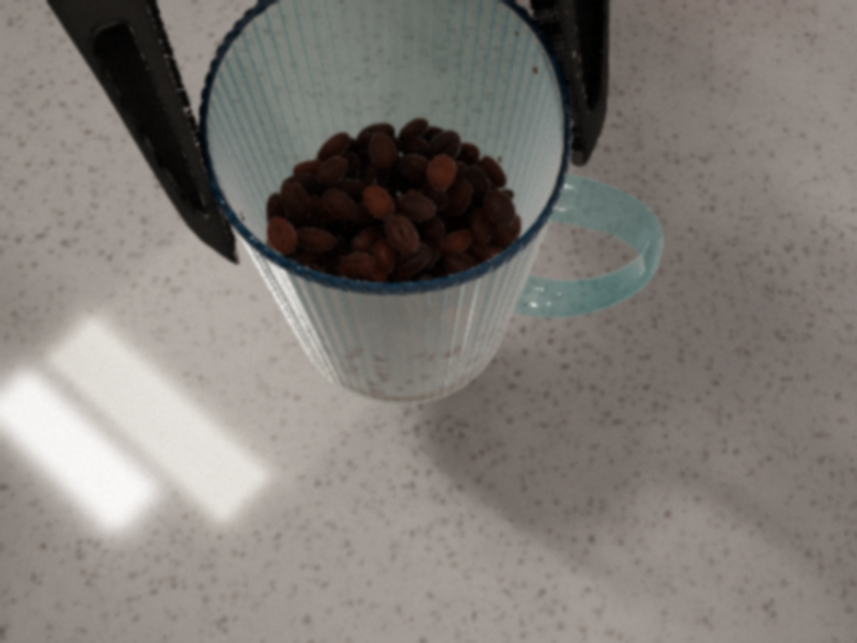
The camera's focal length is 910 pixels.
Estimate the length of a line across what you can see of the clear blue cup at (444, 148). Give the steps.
Actual span ~ 8.2 cm
Endpoints: (254, 262), (565, 77)
Span in the image = sqrt((565 - 254)**2 + (262 - 77)**2) = 362 px
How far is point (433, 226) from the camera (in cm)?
25.3
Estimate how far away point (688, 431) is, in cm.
37.9
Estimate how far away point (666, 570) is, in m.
0.36
